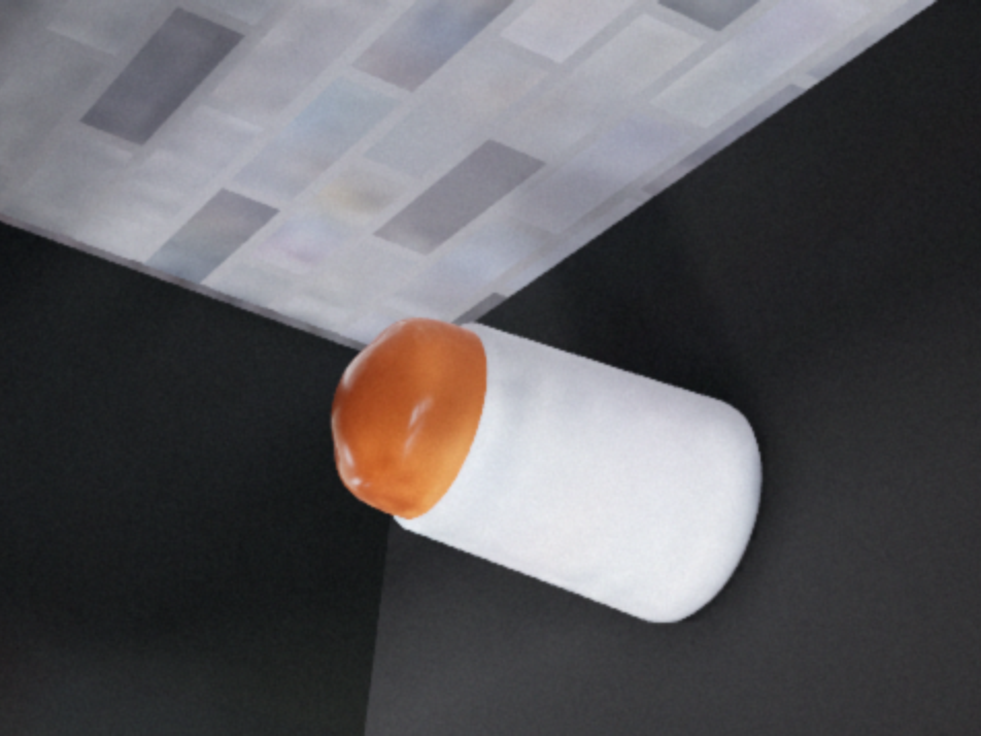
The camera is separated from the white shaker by 30 cm.
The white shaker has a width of 3 cm.
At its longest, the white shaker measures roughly 6 cm.
